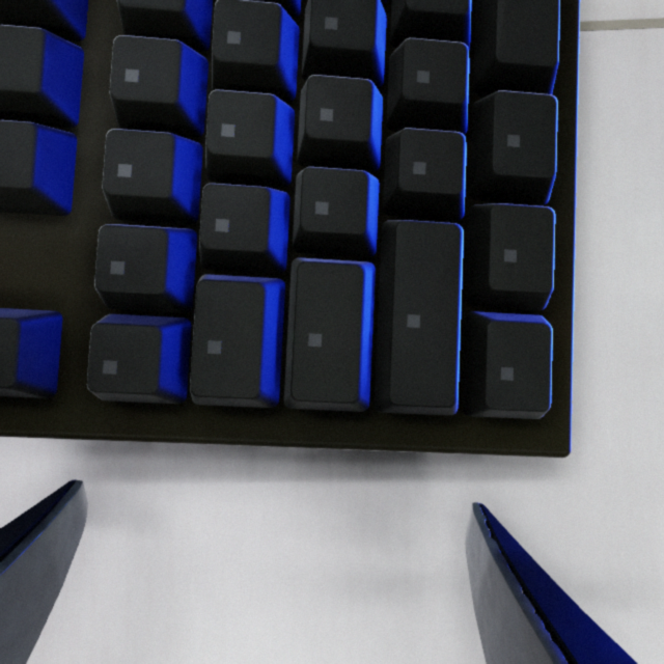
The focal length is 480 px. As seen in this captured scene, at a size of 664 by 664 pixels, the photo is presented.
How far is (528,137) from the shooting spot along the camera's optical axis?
9.8 centimetres

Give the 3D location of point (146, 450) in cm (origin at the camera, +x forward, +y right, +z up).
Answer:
(13.1, -5.0, -3.2)

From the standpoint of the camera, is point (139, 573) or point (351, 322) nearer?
point (351, 322)

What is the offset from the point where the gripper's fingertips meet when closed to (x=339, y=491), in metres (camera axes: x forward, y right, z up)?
(0.014, 0.014, 0.000)

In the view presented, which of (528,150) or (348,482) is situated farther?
(348,482)

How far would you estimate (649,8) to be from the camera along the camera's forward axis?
0.13 meters

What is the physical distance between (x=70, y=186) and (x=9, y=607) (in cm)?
8.1

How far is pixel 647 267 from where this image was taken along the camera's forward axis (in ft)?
0.41

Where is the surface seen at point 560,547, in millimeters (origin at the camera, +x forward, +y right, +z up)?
(121, 57, -54)

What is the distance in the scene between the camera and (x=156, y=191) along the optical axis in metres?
0.09

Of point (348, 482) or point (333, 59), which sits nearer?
point (333, 59)

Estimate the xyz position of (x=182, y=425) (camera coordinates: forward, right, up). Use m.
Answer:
(0.099, -0.031, -0.019)

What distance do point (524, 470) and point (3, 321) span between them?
12.1 centimetres

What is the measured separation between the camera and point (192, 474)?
0.424 feet

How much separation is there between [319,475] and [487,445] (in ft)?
0.15

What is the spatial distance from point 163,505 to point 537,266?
0.361 feet

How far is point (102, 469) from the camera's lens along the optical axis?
131 mm

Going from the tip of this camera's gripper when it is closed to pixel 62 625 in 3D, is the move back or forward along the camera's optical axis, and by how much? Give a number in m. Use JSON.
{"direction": "forward", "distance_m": 0.018}

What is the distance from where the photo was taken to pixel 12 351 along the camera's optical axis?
8.9 centimetres

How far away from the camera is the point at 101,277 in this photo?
0.09 metres

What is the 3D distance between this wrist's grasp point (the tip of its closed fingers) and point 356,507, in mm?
24

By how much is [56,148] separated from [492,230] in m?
0.09

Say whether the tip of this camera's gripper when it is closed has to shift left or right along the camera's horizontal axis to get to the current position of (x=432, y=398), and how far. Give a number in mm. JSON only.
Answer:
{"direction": "right", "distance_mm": 32}

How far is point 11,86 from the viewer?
92mm

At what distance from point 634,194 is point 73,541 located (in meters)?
0.16
